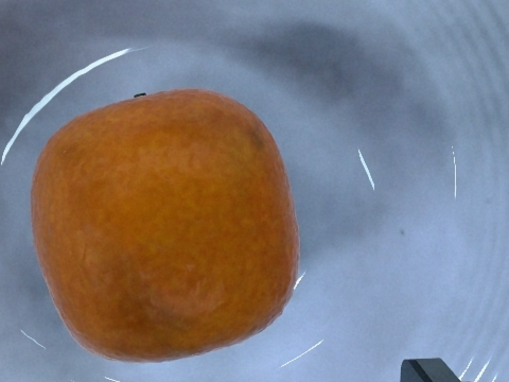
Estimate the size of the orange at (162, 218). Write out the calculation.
Physical size: about 6.5 cm
Edge pixels: (130, 98), (200, 355)
Size in pixels = sqrt((200 - 130)^2 + (355 - 98)^2) = 266 px
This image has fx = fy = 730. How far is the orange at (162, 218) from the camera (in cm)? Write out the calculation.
Distance from the camera = focal length * physical size / size in pixels = 730 * 6.5 / 266 = 17.8 cm
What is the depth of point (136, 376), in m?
0.248
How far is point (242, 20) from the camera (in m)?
0.223
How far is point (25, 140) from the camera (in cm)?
23.3
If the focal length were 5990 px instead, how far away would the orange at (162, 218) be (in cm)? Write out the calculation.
Distance from the camera = focal length * physical size / size in pixels = 5990 * 6.5 / 266 = 146.4 cm
